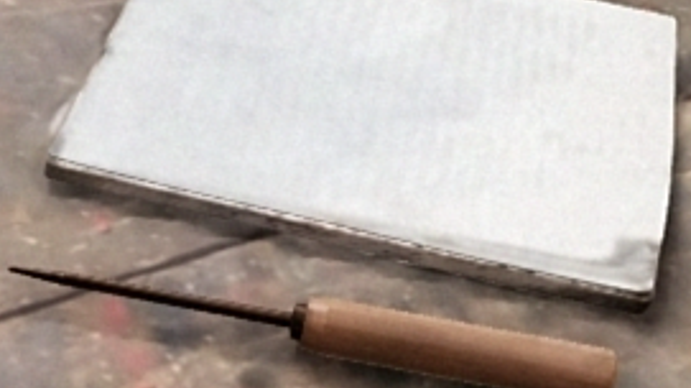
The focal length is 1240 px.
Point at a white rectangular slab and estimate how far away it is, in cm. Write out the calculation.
Pixel: (304, 128)
Endpoints: (107, 39), (670, 169)
Size in pixels = sqrt((670 - 107)**2 + (169 - 39)**2) = 578 px
Actual size ~ 23.3 cm
Depth = focal length * actual size / size in pixels = 1240 * 23.3 / 578 = 50.0 cm
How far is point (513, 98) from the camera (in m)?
0.510
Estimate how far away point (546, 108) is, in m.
0.507
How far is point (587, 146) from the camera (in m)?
0.495
